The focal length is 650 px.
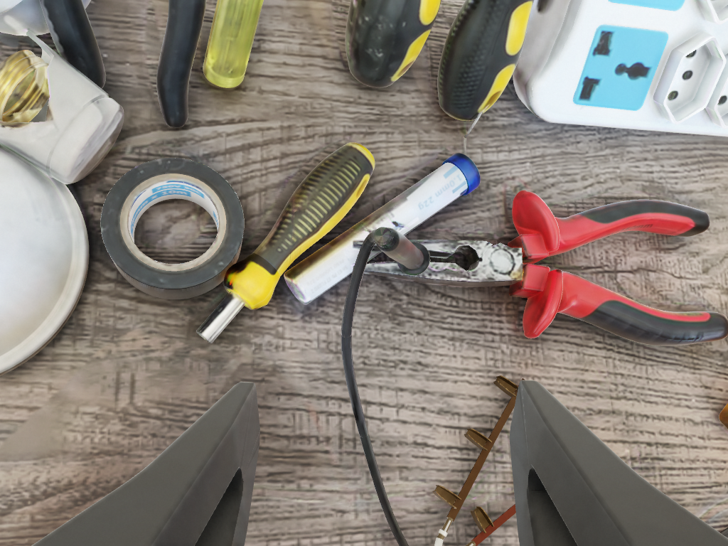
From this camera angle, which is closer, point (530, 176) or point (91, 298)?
point (91, 298)

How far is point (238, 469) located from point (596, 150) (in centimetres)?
25.5

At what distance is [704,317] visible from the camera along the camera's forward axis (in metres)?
0.27

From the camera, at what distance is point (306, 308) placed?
255mm

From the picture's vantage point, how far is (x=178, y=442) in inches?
3.53

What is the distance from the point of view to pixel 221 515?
0.10 metres

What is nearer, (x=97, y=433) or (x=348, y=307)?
(x=348, y=307)

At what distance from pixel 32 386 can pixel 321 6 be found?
0.20m

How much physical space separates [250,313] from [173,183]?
0.06 meters

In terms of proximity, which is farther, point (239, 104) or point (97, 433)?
point (239, 104)

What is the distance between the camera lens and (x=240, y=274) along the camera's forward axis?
234 mm

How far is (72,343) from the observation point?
0.23 m

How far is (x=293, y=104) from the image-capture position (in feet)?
0.90

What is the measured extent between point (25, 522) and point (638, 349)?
9.79 inches

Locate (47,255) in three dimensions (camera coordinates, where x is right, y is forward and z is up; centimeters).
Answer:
(-10.4, 21.4, 0.6)

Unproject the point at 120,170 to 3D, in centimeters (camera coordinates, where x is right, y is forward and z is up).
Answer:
(-9.5, 25.2, 4.0)

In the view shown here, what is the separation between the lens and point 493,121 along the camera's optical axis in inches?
11.62
